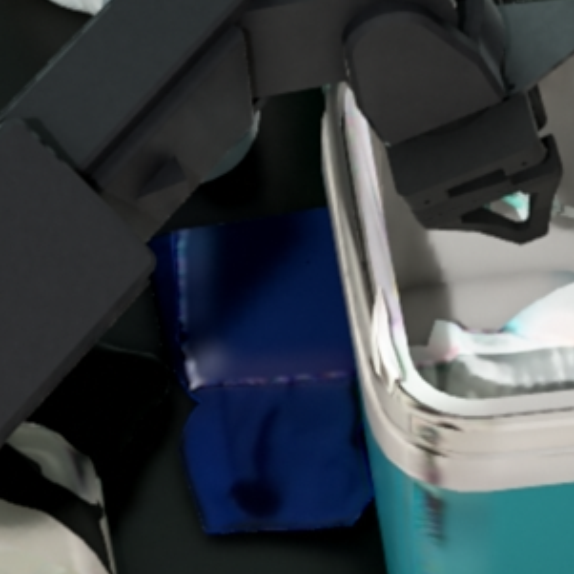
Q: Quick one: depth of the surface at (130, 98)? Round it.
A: 1.4 m
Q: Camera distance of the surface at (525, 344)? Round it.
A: 1.8 m
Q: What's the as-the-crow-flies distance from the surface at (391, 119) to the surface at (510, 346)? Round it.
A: 0.3 m
